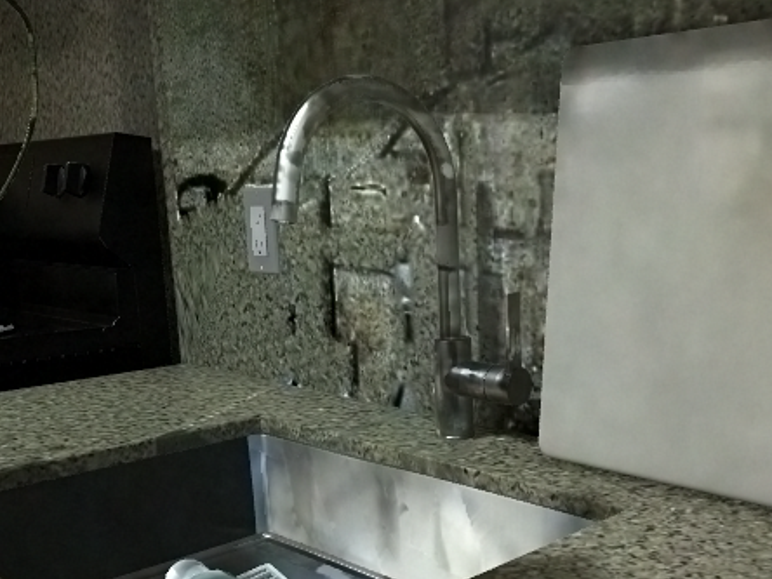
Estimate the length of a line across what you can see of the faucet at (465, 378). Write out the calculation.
True size: about 10.9 cm
Opposite edges: (465, 335), (465, 439)
Size in pixels = 439 - 335 = 104 px
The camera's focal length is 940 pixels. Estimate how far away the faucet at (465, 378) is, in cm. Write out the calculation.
Distance = focal length * true size / size in pixels = 940 * 10.9 / 104 = 98.5 cm
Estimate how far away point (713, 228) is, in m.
0.766
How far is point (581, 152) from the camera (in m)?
0.851
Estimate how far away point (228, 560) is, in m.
1.064
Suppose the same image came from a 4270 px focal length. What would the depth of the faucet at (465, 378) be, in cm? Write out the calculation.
Distance = focal length * true size / size in pixels = 4270 * 10.9 / 104 = 447.5 cm
